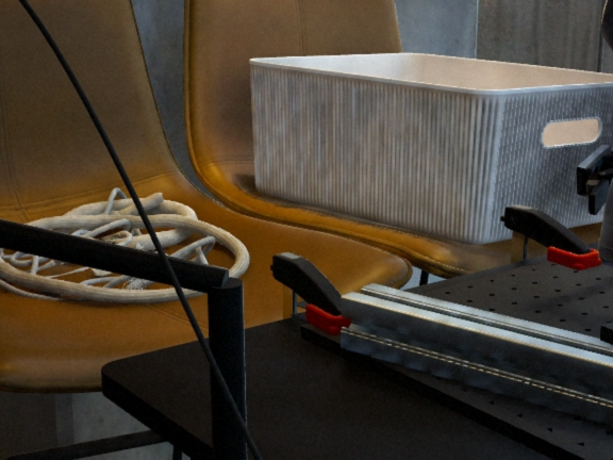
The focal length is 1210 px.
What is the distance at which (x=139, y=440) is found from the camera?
3.374ft

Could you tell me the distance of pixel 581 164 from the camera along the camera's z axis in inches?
46.17

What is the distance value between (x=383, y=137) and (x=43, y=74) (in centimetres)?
40.0

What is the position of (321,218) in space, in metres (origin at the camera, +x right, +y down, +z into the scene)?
(0.017, -0.012, 1.312)

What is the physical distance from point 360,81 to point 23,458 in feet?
1.779

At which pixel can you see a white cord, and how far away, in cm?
(2, 283), 116.4 cm

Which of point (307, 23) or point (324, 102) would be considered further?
point (307, 23)

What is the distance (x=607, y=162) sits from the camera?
1195 mm

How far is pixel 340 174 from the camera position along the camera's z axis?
1.333 m

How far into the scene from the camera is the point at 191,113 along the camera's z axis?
1472 millimetres

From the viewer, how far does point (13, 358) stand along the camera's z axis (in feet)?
3.109

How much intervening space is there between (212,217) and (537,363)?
664 mm

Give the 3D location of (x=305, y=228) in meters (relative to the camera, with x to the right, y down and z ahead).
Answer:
(-0.001, -0.002, 1.318)

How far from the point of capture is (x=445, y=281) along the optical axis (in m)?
1.054

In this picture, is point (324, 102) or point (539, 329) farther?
point (324, 102)

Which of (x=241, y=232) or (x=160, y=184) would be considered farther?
(x=160, y=184)

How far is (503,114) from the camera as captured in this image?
1.182 m

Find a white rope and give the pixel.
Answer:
(103, 296)

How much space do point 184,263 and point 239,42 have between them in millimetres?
902
